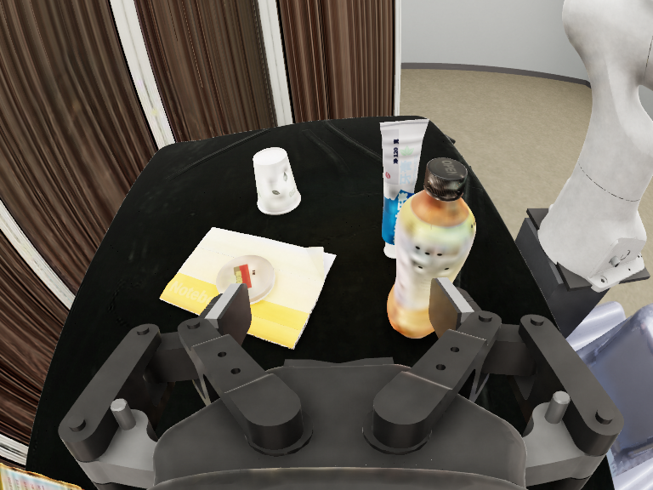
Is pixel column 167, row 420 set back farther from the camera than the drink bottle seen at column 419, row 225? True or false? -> true
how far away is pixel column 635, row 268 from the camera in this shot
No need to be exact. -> 0.36 meters
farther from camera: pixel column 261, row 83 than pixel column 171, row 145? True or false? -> true
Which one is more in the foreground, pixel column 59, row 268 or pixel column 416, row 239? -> pixel column 416, row 239
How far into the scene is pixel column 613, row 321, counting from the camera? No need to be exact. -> 0.66 meters
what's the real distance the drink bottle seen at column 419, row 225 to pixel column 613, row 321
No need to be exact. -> 0.88 meters
